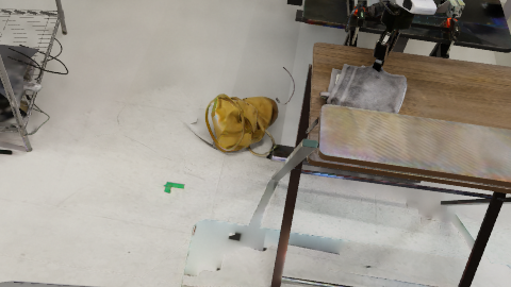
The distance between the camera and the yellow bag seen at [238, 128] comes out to 2.1 metres.
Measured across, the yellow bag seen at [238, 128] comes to 0.3 metres.
